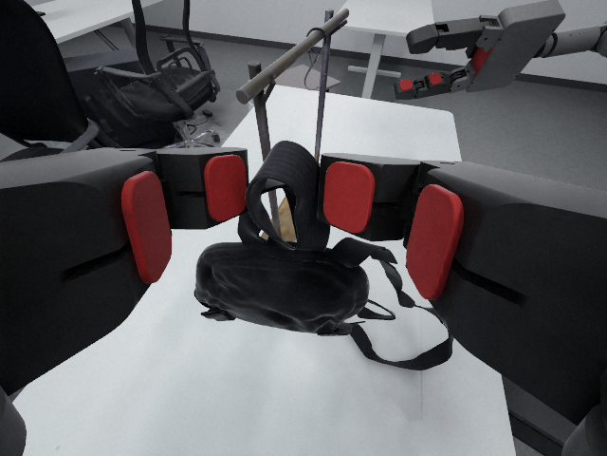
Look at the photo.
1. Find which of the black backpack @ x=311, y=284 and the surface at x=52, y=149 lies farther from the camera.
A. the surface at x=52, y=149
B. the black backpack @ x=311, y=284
A.
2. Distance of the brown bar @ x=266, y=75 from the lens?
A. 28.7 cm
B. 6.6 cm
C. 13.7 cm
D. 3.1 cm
A.
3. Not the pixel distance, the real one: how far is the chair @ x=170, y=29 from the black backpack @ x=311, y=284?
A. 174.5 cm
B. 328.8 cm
A.
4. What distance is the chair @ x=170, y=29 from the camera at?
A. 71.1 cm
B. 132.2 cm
B.
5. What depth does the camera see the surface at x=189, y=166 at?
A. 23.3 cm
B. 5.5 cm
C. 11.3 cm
C.
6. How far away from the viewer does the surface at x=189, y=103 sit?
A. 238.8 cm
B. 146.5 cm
B.
